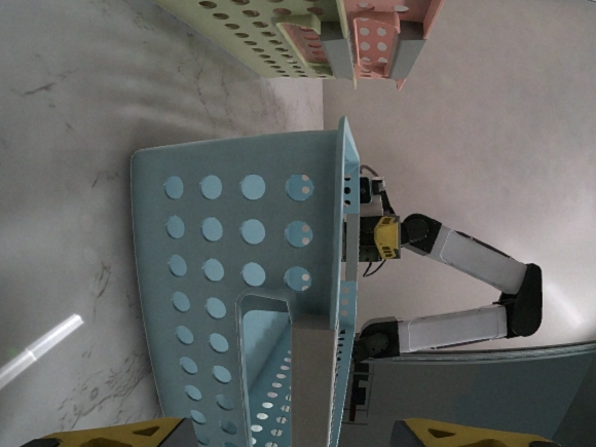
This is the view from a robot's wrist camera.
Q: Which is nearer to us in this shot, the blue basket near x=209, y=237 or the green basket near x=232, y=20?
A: That's the green basket.
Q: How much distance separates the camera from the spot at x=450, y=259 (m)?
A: 0.525 metres.
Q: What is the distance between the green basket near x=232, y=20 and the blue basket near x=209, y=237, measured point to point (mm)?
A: Around 122 millimetres.
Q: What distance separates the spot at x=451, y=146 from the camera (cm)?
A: Depth: 72.2 centimetres.
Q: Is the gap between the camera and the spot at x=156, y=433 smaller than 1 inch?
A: no
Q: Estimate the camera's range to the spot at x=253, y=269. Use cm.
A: The spot at x=253, y=269 sits about 27.4 centimetres away.
